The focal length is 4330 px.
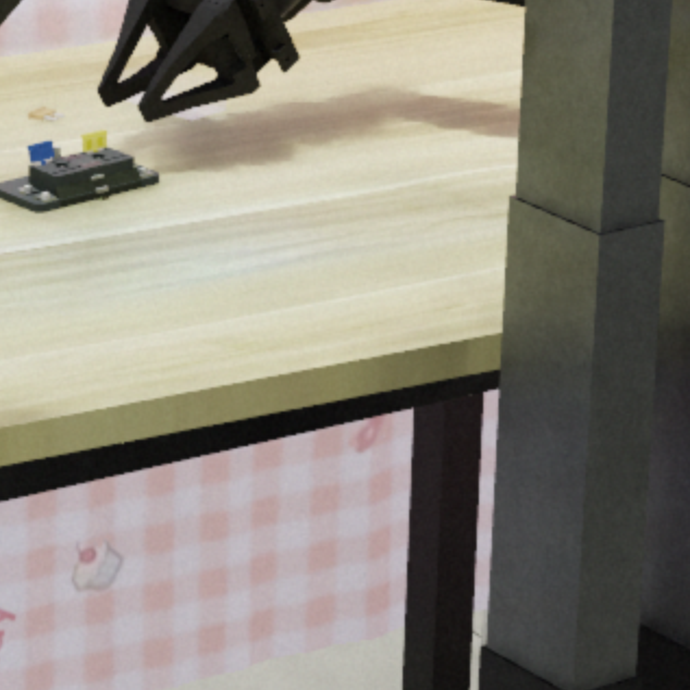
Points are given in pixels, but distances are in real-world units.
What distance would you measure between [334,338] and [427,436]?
2.341 feet

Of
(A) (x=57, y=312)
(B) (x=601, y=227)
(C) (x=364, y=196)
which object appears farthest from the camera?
(C) (x=364, y=196)

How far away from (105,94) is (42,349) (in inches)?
13.88

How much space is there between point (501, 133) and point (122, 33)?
0.847 feet

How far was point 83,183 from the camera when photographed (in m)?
2.628

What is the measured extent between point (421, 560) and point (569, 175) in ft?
3.026

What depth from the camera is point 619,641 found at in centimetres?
236.6

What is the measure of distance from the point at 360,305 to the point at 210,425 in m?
0.161

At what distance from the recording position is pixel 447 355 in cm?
242.5

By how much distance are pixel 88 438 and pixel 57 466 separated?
54mm

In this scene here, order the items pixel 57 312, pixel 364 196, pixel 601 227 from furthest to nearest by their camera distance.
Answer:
pixel 364 196 > pixel 57 312 > pixel 601 227

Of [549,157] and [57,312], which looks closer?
[549,157]

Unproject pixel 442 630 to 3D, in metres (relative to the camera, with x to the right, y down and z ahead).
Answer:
(0.072, 0.209, 3.172)

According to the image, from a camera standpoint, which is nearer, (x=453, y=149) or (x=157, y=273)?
(x=157, y=273)

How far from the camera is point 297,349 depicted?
2.404m

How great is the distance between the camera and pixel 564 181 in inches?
89.86

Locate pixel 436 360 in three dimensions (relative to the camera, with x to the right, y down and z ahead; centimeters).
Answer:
(5.1, 0.9, 242.2)

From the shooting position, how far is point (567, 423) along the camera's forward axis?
91.16 inches

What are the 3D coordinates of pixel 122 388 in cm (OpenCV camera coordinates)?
(-12.0, 2.3, 233.9)

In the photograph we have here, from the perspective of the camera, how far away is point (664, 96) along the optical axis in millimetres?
2265

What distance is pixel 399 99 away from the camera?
112.19 inches

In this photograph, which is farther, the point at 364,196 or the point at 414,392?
the point at 364,196

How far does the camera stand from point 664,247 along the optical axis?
7.775 ft
